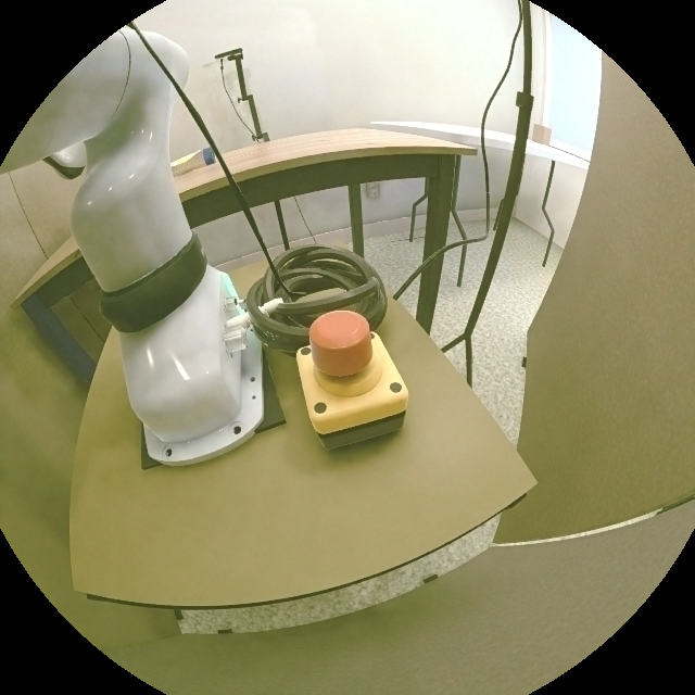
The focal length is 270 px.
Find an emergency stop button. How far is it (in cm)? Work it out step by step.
Pixel: (351, 340)
Edges: (336, 310), (345, 375)
Span in the image = √((345 − 336)² + (375 − 310)²) = 66 px
Real span ≈ 4.4 cm
Distance = focal length × real span ÷ span in the image = 270 × 4.4 ÷ 66 = 18.0 cm
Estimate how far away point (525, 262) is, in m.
1.426
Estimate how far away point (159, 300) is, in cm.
17.9
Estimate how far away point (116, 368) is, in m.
0.310
